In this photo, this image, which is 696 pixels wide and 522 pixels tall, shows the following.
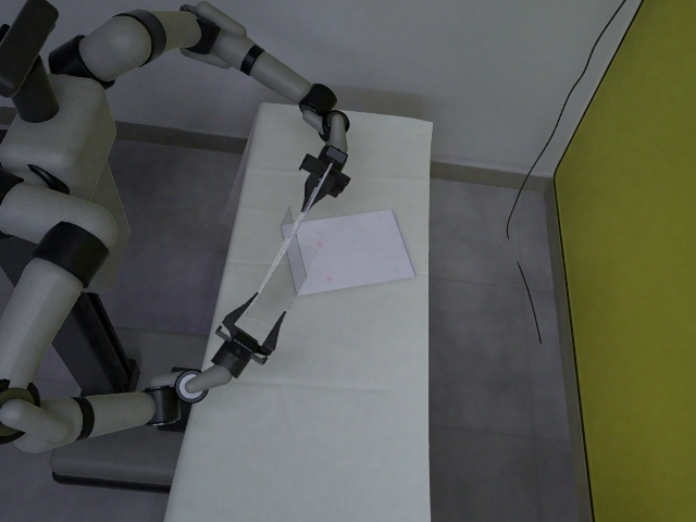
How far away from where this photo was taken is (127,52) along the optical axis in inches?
40.55

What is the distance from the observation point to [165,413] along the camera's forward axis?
1.056 meters

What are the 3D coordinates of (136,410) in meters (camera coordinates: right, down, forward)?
(-0.334, 0.236, 1.009)

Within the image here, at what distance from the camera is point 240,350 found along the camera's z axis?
1.035 m

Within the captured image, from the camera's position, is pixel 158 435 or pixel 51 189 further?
pixel 158 435

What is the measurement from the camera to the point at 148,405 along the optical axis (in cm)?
103.3

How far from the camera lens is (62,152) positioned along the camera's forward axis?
93.9 centimetres

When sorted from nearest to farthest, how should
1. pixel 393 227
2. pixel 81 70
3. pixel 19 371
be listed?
pixel 19 371 < pixel 81 70 < pixel 393 227

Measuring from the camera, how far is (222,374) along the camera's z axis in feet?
3.561

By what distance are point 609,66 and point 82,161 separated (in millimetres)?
1877

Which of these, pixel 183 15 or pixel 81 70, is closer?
pixel 81 70

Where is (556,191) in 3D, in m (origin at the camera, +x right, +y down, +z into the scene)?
(0.852, -0.282, 2.612)

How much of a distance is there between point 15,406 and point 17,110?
0.435 metres

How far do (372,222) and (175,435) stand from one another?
0.856 meters

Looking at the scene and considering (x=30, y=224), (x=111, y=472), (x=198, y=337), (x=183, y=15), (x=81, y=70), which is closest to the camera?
(x=30, y=224)

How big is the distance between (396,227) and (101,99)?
813 millimetres

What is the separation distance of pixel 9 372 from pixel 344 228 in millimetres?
924

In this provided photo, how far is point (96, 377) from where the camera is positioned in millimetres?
1697

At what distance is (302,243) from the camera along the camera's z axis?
1577mm

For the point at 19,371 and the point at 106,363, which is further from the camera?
the point at 106,363

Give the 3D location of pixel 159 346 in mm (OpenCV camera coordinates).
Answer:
(-593, 268, 2007)

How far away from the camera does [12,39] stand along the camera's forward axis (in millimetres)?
850

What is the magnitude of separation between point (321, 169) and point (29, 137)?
530mm
